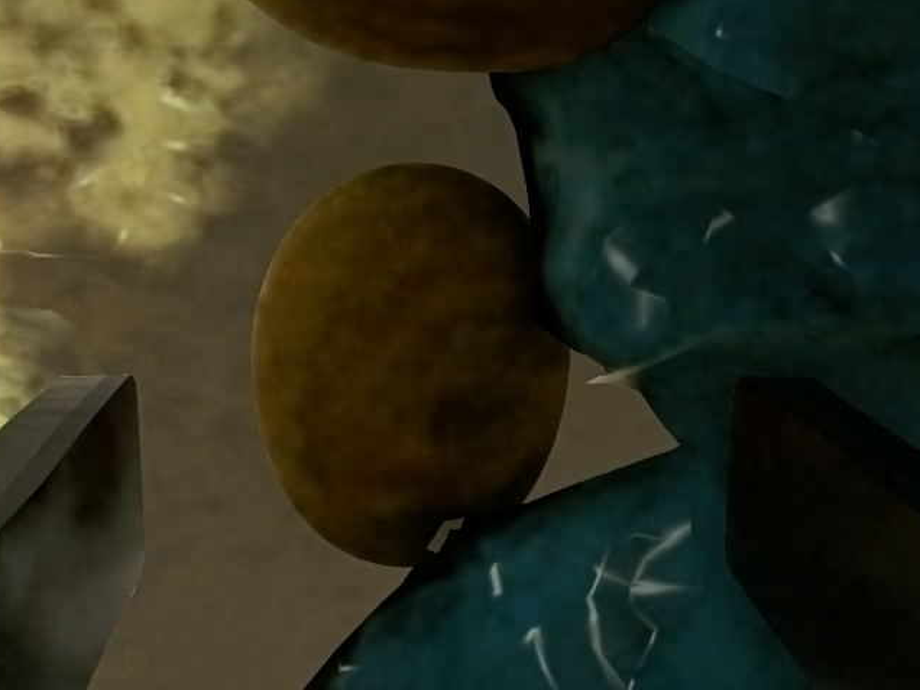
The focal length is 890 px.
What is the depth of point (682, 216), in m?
0.10
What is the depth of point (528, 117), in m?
0.12
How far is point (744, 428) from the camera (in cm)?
9.0
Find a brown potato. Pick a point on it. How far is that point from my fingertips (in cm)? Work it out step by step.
Where the fingertips would meet: at (430, 448), depth ≈ 9.9 cm
Brown potato: at (389, 385), depth ≈ 11.1 cm
Forward = object depth - fingertip depth = 11.1 - 9.9 = 1.2 cm
Right of the fingertips ≈ -0.4 cm
Down from the fingertips ≈ -0.5 cm
Total distance = sqrt(forward^2 + right^2 + down^2) = sqrt(1.2^2 + (-0.4)^2 + (-0.5)^2) = 1.4 cm
